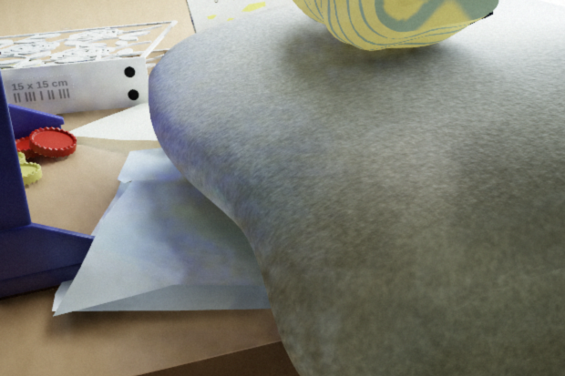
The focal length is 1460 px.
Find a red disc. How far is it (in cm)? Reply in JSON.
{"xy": [45, 138], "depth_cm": 96.0}
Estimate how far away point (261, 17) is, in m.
0.88
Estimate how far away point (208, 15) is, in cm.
110.7
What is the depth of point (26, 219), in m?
0.74
